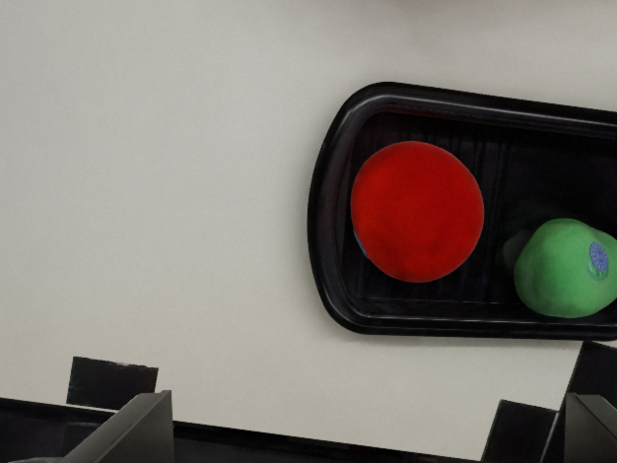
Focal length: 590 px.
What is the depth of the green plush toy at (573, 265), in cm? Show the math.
Actual size ≈ 6.2 cm
Endpoints: (551, 316), (591, 227)
Size in the image = √((591 - 551)² + (316 - 227)²) = 98 px
Depth = focal length × actual size / size in the image = 590 × 6.2 / 98 = 37.3 cm
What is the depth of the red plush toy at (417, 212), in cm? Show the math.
Actual size ≈ 8.0 cm
Endpoints: (417, 142), (417, 282)
Size in the image = 282 - 142 = 140 px
Depth = focal length × actual size / size in the image = 590 × 8.0 / 140 = 33.7 cm
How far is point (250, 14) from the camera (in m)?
0.345
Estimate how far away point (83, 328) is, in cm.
36.0
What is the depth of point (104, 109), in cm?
33.8
